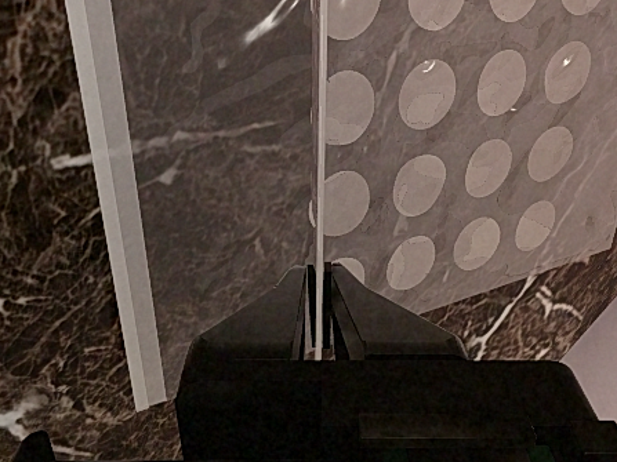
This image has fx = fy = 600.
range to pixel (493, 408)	10 centimeters
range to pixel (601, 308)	44 centimeters
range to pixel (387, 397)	10 centimeters
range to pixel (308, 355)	31 centimeters
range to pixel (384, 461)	9 centimeters
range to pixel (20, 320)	23 centimeters
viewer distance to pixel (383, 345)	11 centimeters
